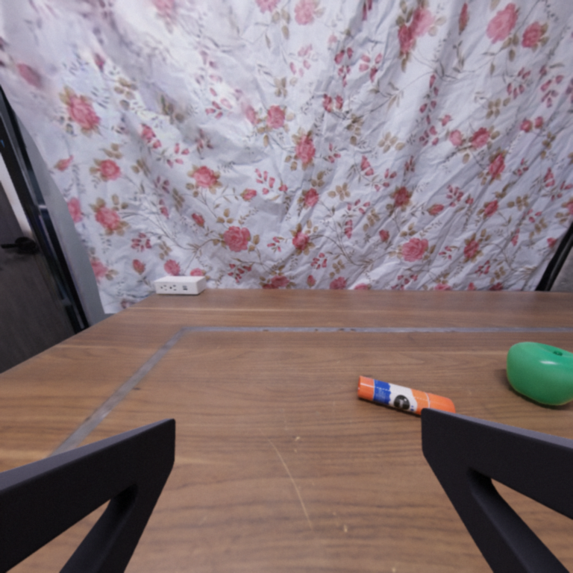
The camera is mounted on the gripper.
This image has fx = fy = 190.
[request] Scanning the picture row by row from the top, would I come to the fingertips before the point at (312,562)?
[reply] yes
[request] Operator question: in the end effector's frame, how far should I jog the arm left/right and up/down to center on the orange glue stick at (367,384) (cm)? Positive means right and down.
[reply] [10.4, 7.7]
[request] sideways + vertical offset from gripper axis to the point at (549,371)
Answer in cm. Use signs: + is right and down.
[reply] [31.9, 5.2]
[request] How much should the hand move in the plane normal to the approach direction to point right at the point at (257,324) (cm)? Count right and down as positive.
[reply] [-7.2, 2.8]
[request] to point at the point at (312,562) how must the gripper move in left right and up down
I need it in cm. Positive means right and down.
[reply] [1.5, 14.8]
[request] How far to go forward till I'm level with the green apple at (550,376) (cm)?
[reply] 17.3
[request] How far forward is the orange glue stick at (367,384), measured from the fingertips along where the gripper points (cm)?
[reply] 19.4
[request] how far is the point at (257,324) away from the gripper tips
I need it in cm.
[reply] 39.4
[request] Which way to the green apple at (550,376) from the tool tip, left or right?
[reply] right
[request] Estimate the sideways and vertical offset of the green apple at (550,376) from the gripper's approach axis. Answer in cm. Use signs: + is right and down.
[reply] [32.0, 5.7]
